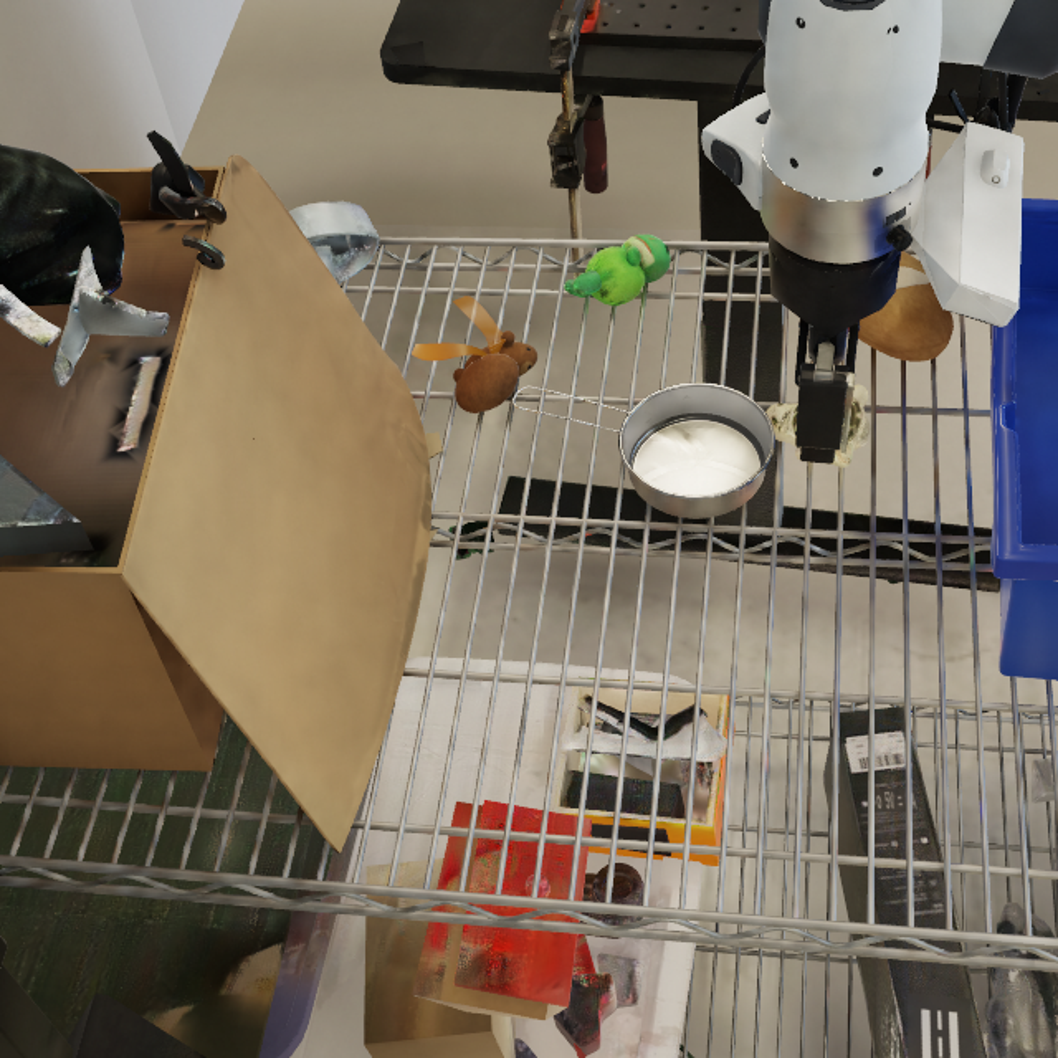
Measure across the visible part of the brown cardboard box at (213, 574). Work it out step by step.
True size ≈ 34.6 cm
Endpoints: (163, 770), (302, 233)
Size in the image = √((302 - 163)² + (770 - 233)²) = 555 px
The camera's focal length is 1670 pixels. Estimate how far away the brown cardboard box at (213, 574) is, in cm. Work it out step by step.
Depth = focal length · true size / size in the image = 1670 · 34.6 / 555 = 104.1 cm
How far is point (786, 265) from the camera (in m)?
0.940
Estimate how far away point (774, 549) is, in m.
1.030
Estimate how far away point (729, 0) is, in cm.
131.5
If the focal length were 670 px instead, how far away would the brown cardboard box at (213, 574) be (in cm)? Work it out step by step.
Depth = focal length · true size / size in the image = 670 · 34.6 / 555 = 41.8 cm
